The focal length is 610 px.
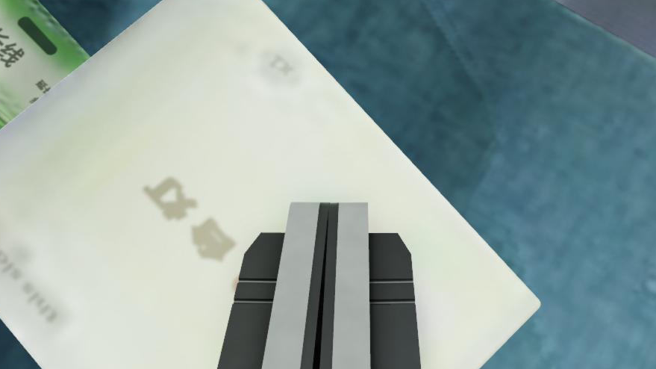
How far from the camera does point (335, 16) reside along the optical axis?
35.0 centimetres

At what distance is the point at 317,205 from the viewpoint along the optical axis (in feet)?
0.34

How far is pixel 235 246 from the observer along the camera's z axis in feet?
0.40

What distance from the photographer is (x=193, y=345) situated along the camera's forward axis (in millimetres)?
120

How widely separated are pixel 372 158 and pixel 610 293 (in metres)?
0.24

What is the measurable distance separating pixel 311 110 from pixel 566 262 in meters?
0.24

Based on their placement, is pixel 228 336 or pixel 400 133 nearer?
pixel 228 336

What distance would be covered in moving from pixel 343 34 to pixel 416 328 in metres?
0.28

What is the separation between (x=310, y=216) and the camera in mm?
101

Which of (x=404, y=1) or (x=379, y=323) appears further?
(x=404, y=1)

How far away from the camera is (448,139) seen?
33.3 cm

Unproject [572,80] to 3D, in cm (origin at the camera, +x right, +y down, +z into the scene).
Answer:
(13.8, -5.9, 33.4)

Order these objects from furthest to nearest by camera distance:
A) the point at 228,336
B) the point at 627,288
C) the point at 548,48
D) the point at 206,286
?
the point at 548,48, the point at 627,288, the point at 206,286, the point at 228,336

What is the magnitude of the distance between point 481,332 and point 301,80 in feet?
0.21

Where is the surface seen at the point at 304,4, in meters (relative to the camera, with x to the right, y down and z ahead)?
(-0.013, -0.104, 0.353)

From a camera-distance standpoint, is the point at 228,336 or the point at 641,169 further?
the point at 641,169

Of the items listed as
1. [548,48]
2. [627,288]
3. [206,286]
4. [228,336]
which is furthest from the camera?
[548,48]

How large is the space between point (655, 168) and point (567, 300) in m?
0.09

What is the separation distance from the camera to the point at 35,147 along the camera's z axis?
130 mm

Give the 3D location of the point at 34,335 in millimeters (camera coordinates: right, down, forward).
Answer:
(-57, 29, 123)

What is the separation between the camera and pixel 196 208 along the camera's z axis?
125 millimetres

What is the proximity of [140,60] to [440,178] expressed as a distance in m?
0.22

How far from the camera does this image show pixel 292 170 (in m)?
0.12
